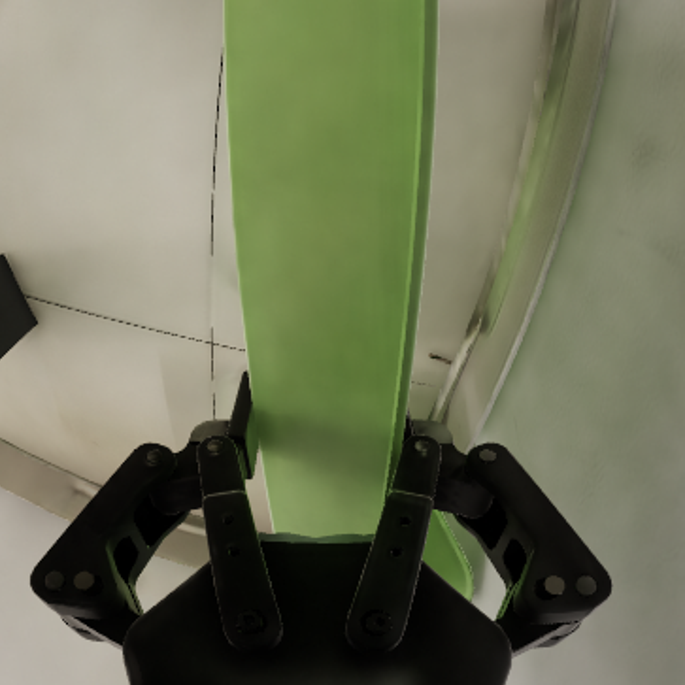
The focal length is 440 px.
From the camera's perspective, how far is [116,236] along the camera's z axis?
43.9 centimetres

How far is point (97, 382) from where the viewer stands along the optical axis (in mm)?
581

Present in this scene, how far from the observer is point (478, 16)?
0.282 metres

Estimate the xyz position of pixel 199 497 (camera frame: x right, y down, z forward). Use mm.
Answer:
(-43, 48, 125)

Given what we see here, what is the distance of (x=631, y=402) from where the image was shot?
184mm

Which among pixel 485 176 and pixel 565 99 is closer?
pixel 565 99

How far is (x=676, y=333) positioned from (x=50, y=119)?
561 mm

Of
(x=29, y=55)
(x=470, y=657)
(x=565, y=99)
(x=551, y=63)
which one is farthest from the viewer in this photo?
(x=29, y=55)

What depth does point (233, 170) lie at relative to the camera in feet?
0.333

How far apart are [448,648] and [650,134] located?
24.3 centimetres

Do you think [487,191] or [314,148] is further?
[487,191]

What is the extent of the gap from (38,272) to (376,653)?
1.945ft

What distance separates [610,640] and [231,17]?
26.7 cm

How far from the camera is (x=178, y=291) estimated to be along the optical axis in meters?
0.471

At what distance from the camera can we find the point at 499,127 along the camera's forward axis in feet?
1.104

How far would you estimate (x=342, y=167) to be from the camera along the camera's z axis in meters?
0.091

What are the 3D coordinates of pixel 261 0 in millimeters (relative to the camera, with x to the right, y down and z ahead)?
(-18, -74, 75)

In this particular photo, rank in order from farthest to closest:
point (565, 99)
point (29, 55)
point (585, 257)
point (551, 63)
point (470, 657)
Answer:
point (29, 55) → point (551, 63) → point (565, 99) → point (585, 257) → point (470, 657)

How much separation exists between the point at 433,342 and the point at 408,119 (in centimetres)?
40.5

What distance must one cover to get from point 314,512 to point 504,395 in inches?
9.69

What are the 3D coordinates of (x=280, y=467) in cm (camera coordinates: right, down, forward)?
(-2.2, 4.6, 15.6)

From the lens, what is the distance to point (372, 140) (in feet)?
0.280

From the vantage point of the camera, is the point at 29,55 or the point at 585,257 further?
the point at 29,55
